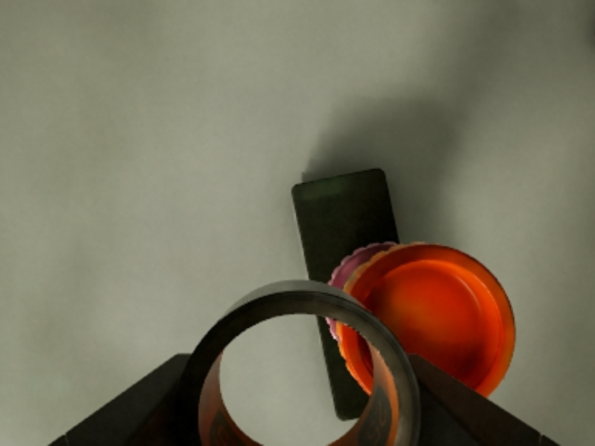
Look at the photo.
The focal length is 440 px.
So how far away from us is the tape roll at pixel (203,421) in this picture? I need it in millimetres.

86 millimetres.

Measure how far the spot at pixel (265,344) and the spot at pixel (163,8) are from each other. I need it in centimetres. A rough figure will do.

21 centimetres.

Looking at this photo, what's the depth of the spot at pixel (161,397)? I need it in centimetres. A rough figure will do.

8 centimetres.

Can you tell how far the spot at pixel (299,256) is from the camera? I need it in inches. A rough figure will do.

10 inches.

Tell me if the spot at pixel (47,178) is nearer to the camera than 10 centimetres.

Nope.

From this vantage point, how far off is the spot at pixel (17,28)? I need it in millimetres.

257 millimetres.

